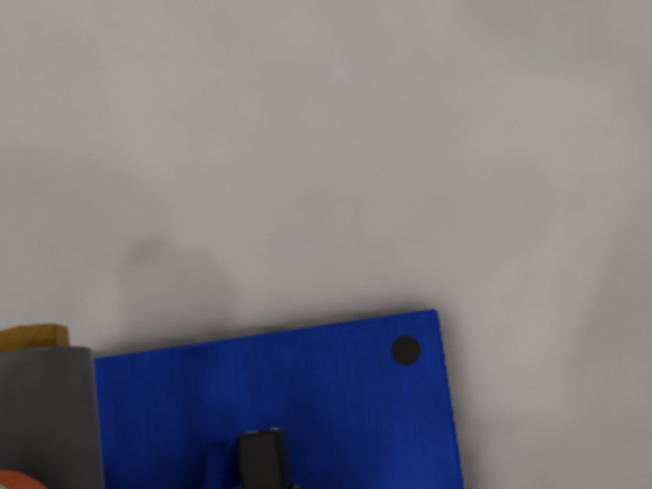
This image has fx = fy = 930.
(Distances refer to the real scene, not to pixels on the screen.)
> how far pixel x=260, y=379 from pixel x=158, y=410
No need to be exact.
3 centimeters
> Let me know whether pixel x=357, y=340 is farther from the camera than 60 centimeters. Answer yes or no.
no
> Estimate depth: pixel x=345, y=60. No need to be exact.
27 centimeters
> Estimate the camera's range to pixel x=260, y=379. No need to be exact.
25 centimeters
